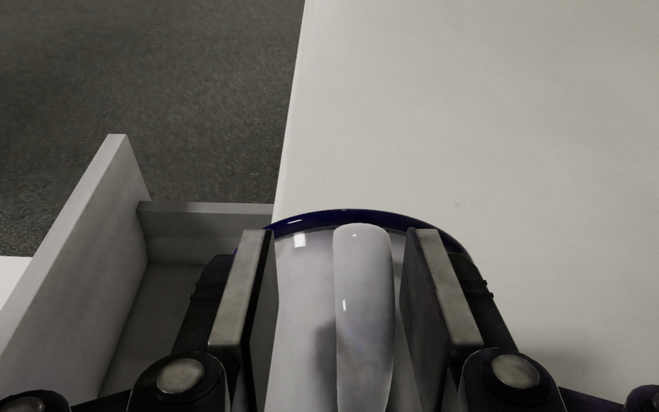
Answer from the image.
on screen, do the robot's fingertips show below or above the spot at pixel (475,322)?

above

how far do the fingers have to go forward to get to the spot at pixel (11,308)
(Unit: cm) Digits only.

14.1

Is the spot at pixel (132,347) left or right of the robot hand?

left

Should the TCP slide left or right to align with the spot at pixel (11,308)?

left

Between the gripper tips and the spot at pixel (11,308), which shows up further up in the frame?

the gripper tips

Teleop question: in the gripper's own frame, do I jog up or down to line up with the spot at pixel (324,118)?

down

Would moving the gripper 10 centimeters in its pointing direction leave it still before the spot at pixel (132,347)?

yes

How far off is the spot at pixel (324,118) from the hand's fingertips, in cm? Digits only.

24.2

